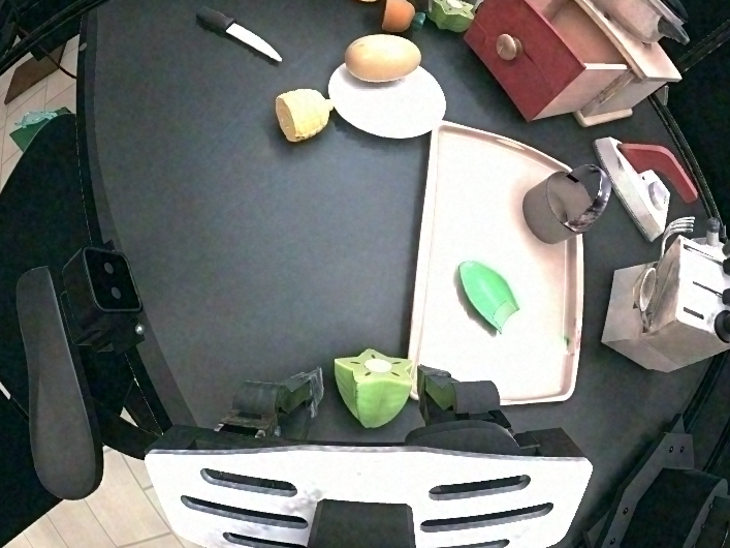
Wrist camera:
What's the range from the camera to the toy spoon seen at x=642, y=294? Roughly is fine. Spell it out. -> nineteen centimetres
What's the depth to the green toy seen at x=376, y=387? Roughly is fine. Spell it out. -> seventeen centimetres
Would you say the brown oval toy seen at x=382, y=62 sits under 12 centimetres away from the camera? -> no
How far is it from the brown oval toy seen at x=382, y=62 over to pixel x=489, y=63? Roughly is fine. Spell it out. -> thirteen centimetres
